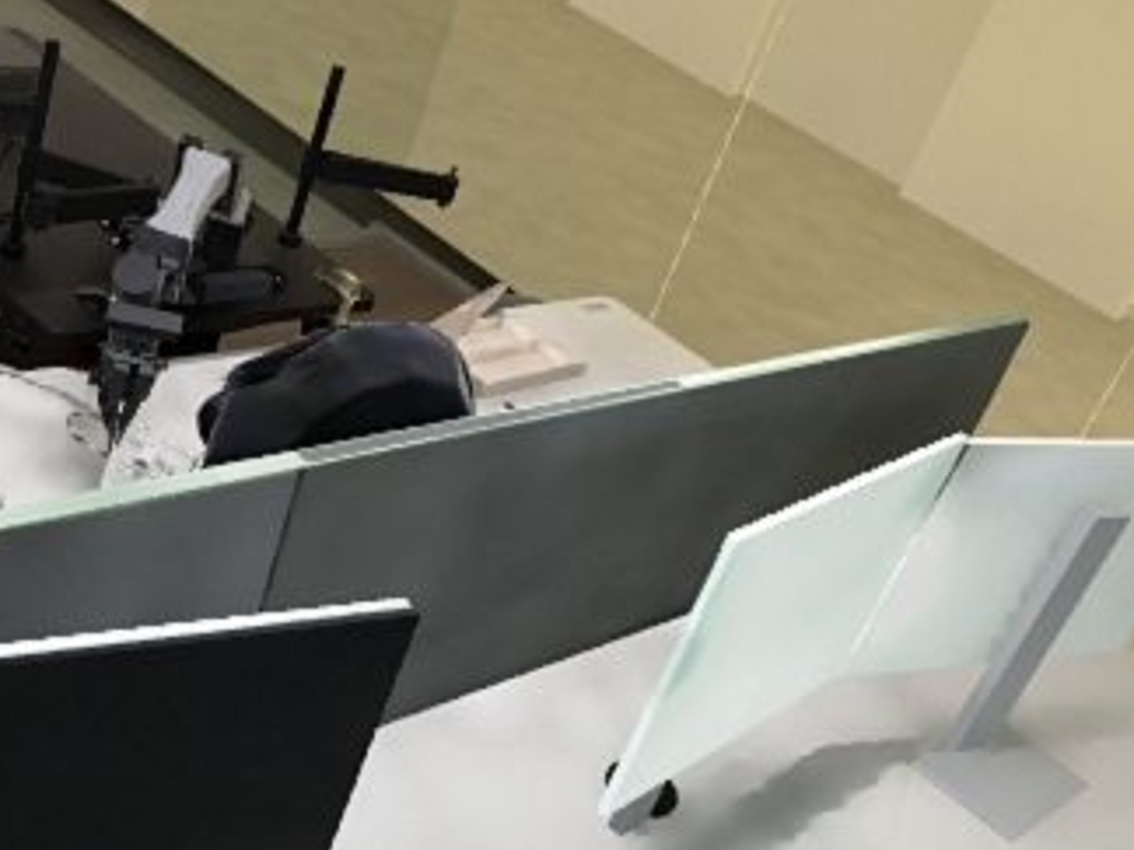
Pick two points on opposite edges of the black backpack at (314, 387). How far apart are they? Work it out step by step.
Physical span ~ 28.7 cm
Edge pixels: (200, 410), (464, 359)
Span in the image = sqrt((464 - 200)**2 + (410 - 359)**2) = 269 px
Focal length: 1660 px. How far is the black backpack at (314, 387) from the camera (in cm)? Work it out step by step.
Distance from the camera = focal length * physical span / span in the image = 1660 * 28.7 / 269 = 177.1 cm
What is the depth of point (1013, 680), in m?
2.188
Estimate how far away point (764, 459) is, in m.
2.245
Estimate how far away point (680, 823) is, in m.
1.938
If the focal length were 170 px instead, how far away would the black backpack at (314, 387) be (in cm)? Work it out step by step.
Distance from the camera = focal length * physical span / span in the image = 170 * 28.7 / 269 = 18.1 cm
